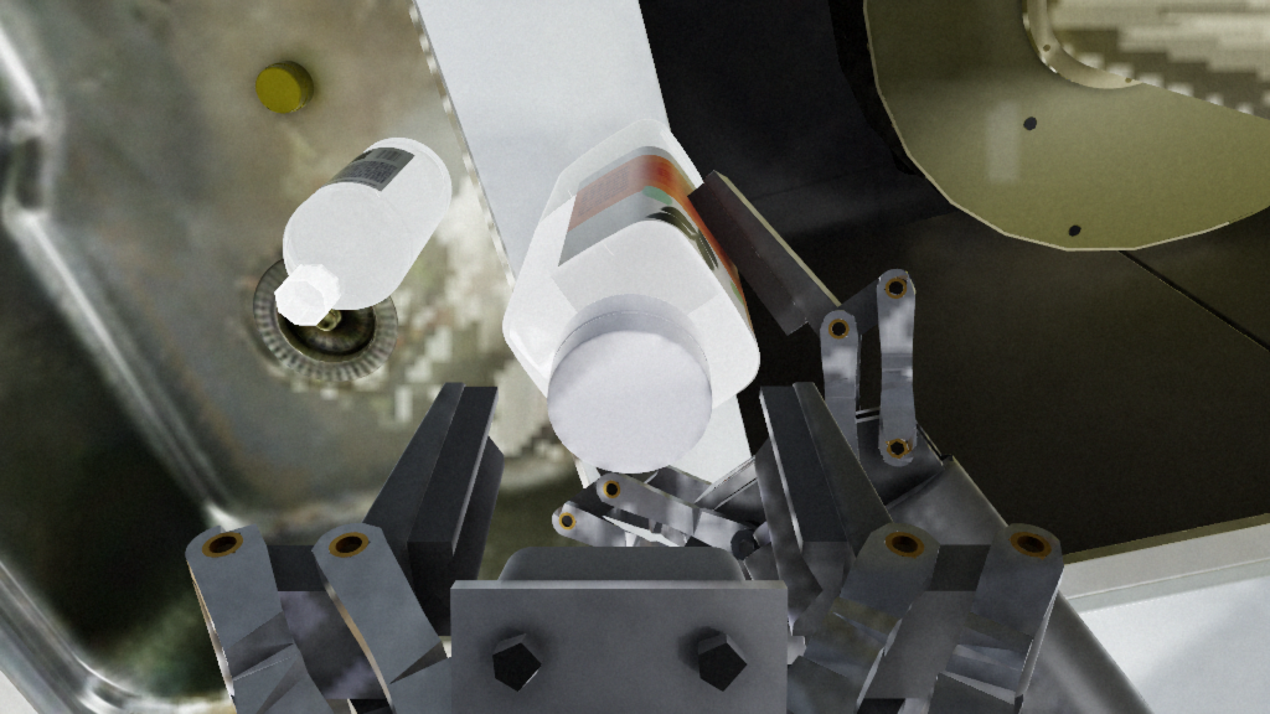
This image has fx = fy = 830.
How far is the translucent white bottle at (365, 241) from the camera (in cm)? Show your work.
Physical span ≈ 6.3 cm
Opposite edges: (318, 190), (401, 280)
Span in pixels = sqrt((401 - 318)^2 + (280 - 190)^2) = 122 px
Distance = focal length * physical span / span in pixels = 830 * 6.3 / 122 = 42.9 cm
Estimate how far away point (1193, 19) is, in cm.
55.8
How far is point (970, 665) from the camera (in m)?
0.112
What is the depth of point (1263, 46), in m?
0.499
